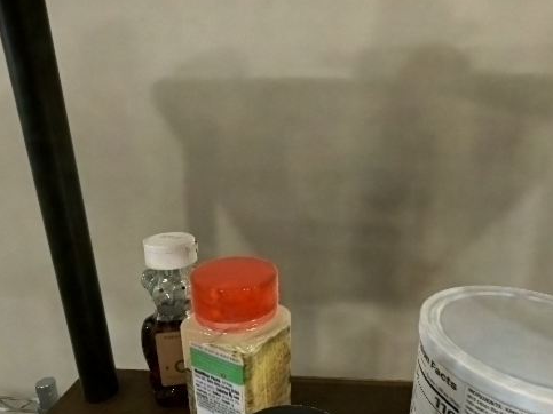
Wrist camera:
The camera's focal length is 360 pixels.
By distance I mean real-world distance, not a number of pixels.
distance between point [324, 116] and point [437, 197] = 15cm
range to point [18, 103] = 26cm
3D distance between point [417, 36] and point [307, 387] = 35cm
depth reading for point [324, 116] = 39cm
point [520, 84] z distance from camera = 36cm
